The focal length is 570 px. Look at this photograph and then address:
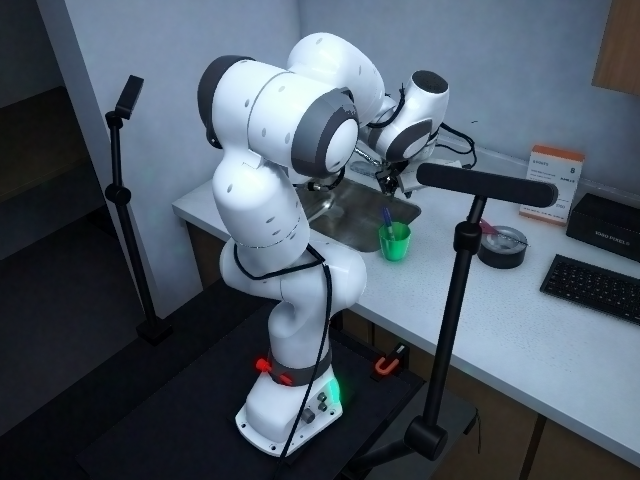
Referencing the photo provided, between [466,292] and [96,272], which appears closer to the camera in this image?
[466,292]

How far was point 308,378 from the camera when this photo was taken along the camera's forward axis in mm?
1056

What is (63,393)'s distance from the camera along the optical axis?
1.26 meters

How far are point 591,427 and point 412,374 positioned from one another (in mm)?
351

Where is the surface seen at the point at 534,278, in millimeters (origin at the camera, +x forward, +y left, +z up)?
(1359, -512, -92)

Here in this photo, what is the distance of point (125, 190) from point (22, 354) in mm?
1506

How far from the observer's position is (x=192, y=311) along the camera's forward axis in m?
1.44

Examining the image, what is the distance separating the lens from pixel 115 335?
246.4 centimetres

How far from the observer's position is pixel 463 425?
3.740 ft

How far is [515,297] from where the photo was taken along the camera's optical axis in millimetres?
1313

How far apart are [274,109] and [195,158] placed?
1.10m

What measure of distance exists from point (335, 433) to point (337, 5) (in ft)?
4.14

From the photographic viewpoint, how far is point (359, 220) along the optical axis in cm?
178.8

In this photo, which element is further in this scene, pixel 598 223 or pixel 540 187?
pixel 598 223

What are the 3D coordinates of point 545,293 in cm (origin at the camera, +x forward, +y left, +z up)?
(131.7, -52.1, -12.4)

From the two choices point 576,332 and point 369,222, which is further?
point 369,222

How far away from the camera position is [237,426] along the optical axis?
111.5cm
